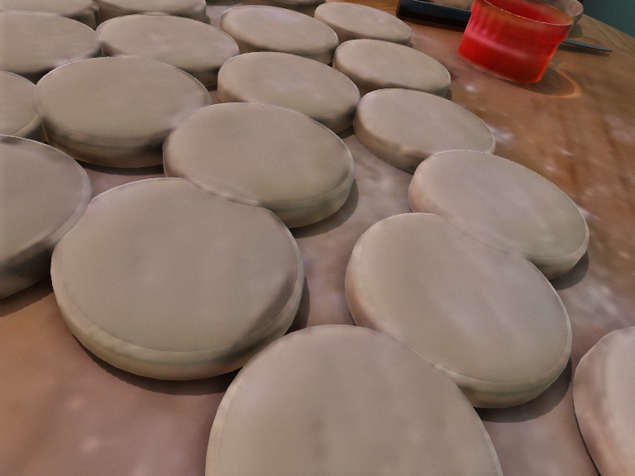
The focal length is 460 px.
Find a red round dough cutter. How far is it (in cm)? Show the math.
Location: (528, 40)
Edges: (467, 23), (555, 51)
Span in pixels = √((555 - 467)² + (51 - 23)²) = 92 px
Real span ≈ 6.3 cm
Depth = focal length × real span / span in pixels = 460 × 6.3 / 92 = 31.5 cm
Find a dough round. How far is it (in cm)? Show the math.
Location: (394, 131)
Edges: (356, 111), (478, 152)
Span in pixels = √((478 - 356)² + (152 - 111)²) = 129 px
Real span ≈ 6.2 cm
Depth = focal length × real span / span in pixels = 460 × 6.2 / 129 = 22.1 cm
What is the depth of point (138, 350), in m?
0.112
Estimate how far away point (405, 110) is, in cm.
23.7
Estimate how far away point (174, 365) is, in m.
0.113
